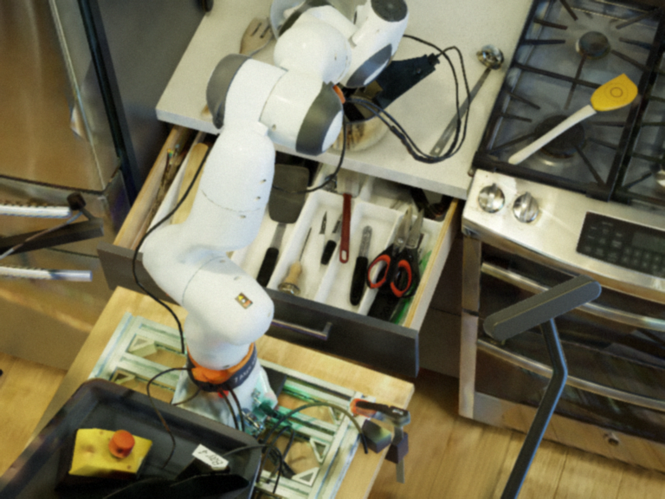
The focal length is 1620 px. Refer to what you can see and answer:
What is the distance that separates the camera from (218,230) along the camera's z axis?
8.218ft

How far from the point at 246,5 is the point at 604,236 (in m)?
0.946

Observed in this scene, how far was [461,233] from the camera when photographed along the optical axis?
3.371 metres

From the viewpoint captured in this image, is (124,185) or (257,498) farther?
(124,185)

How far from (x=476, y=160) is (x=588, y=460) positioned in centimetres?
101.7

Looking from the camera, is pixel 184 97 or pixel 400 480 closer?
pixel 400 480

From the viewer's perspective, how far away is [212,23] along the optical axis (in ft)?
11.298

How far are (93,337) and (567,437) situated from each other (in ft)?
4.090

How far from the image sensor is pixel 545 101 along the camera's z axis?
3.280 meters

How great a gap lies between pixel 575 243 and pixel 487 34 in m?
0.551

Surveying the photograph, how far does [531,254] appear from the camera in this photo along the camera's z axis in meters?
3.117

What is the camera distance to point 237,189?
8.070 ft

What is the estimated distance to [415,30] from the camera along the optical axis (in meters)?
3.405

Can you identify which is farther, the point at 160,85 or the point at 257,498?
the point at 160,85

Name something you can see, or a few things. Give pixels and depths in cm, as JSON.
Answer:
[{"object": "kitchen scissors", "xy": [402, 235], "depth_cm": 324.5}, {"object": "open drawer", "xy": [384, 350], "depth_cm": 311.9}, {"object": "emergency stop box", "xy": [98, 452], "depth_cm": 263.2}, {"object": "black stove grate", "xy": [480, 158], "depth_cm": 314.3}]

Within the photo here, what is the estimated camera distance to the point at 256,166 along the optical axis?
2.448 meters

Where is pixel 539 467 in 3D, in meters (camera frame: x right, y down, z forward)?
(0.492, 0.516, 3.829)

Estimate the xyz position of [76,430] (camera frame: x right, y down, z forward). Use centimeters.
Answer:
(-42.1, 29.7, 265.8)
